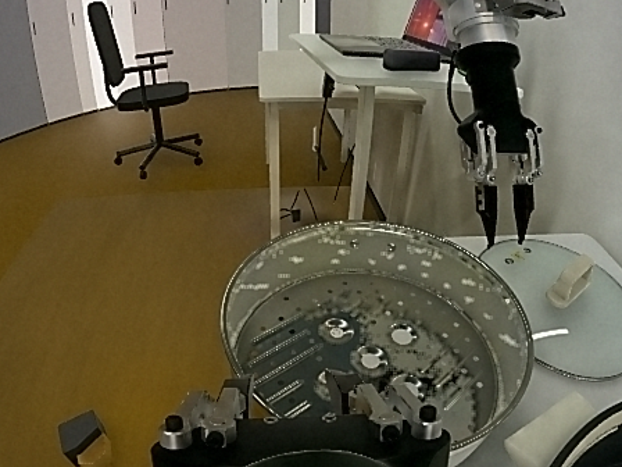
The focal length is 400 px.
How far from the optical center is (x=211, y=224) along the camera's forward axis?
1.95 metres

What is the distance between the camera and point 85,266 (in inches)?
64.11

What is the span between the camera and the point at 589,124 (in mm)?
615

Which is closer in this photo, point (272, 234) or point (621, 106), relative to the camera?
point (621, 106)

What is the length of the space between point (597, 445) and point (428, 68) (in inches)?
25.59

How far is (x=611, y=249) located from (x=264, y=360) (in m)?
0.63

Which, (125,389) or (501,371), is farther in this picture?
(125,389)

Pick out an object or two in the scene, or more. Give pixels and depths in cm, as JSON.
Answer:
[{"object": "black rounded box", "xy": [404, 57], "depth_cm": 63.5}, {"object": "silver steamer basket", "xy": [478, 305], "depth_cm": 43.3}]

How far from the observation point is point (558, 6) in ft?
0.98

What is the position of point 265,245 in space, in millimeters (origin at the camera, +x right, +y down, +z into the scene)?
(-48, 13, 422)

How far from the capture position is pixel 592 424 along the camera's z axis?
17.3 centimetres

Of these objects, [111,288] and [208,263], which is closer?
[111,288]

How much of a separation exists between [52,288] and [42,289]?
0.05m

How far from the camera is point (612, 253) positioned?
22.71 inches

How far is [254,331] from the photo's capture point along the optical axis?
41.9 cm

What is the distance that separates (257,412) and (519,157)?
36.7 centimetres

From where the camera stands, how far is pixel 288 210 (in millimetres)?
2071

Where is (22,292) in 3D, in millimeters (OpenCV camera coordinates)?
(-1281, 258, 1444)
